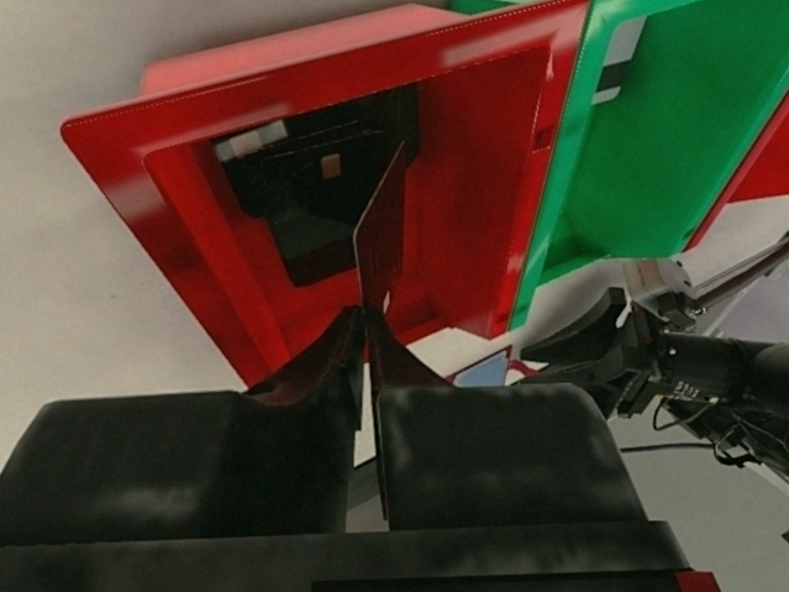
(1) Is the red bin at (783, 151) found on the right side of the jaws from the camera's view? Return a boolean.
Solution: True
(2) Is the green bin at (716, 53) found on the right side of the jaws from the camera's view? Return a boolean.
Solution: True
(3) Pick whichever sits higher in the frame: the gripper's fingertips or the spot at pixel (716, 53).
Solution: The spot at pixel (716, 53)
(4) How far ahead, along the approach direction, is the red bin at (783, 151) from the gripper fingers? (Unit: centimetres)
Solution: 12.3 centimetres
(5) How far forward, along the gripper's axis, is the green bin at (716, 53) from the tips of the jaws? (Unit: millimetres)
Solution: 88 millimetres
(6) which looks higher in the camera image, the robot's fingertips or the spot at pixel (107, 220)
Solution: The spot at pixel (107, 220)
